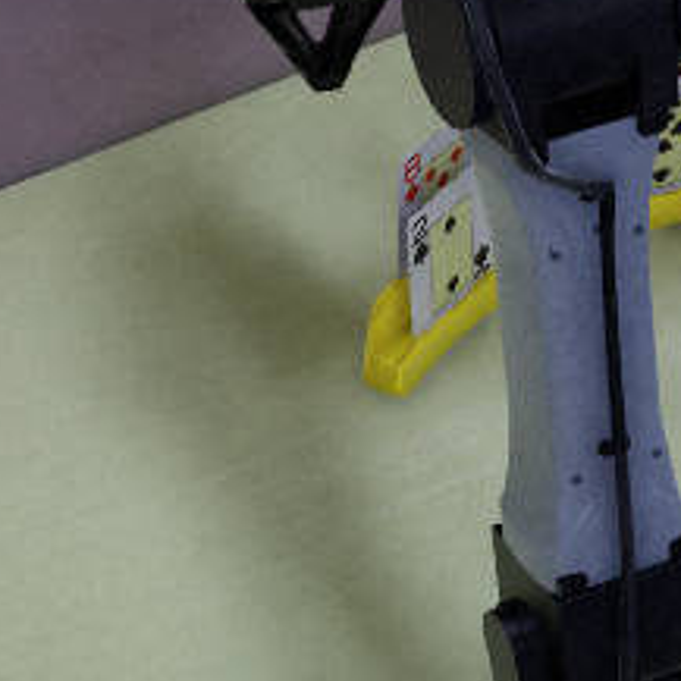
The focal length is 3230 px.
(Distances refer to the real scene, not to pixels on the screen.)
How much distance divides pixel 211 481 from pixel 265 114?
0.253m

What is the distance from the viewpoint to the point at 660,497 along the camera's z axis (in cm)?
123.0

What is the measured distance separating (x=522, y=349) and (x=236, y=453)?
338mm

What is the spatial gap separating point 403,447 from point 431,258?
0.294 ft

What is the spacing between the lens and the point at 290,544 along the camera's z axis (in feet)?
4.851

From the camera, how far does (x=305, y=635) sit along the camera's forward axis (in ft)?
4.732

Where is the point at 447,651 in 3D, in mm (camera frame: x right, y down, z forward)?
(47, 138, 1436)

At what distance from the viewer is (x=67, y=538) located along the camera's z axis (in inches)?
58.35

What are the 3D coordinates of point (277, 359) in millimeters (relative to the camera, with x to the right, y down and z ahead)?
(-30, 9, 1558)

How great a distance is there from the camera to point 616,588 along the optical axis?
123.6cm

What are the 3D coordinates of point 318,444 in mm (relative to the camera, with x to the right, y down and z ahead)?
(-10, 49, 1521)

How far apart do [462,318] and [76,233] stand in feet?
0.667

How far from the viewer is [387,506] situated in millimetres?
1494

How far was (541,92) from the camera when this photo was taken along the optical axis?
1.128m

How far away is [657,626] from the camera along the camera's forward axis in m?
1.253

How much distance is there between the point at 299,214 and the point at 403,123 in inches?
3.37

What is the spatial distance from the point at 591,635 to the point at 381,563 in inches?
9.53

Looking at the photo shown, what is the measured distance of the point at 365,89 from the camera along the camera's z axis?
1691mm
